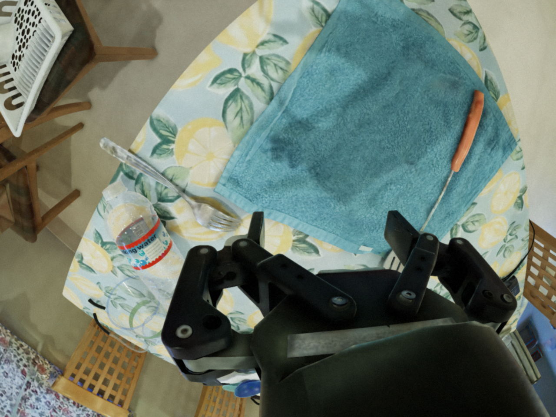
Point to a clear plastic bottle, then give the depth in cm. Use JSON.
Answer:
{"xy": [158, 263], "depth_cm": 25.6}

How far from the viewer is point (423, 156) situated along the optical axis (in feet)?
0.797

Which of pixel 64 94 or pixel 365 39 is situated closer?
pixel 365 39

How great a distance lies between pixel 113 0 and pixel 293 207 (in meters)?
1.224

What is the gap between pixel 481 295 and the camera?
0.231ft

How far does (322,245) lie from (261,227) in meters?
0.192

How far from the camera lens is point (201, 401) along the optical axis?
956 millimetres

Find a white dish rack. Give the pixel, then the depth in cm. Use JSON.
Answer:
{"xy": [37, 76], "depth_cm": 30.5}

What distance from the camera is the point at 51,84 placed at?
410mm

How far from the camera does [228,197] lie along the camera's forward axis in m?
0.270

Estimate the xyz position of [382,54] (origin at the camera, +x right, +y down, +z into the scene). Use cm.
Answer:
(10.2, -15.0, 19.0)

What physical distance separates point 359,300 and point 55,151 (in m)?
1.618

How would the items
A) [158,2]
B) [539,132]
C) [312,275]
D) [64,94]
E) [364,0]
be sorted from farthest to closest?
[539,132] > [158,2] > [64,94] > [364,0] > [312,275]

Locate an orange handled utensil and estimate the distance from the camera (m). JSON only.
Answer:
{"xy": [458, 154], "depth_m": 0.231}

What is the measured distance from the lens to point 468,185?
26.1 centimetres

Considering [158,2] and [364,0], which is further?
[158,2]

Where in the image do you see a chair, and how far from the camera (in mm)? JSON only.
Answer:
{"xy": [23, 174], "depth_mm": 579}

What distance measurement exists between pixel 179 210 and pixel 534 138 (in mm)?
1931

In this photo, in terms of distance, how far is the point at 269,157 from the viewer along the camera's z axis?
246 millimetres

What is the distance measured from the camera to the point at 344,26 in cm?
17.6

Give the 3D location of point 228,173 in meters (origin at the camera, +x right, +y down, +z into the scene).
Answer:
(-0.053, -0.037, 0.255)
